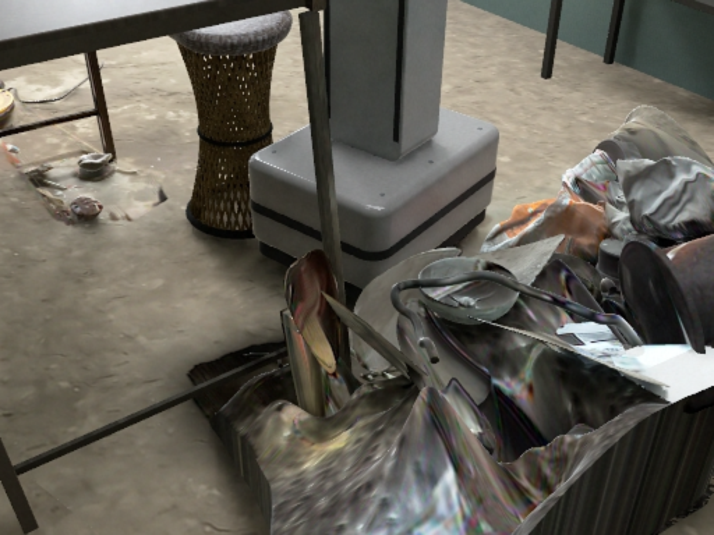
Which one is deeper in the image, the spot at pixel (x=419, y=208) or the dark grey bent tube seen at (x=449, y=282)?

the spot at pixel (x=419, y=208)

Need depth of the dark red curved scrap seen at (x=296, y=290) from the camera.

1.44m

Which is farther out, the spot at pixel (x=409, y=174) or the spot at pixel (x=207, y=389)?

the spot at pixel (x=409, y=174)

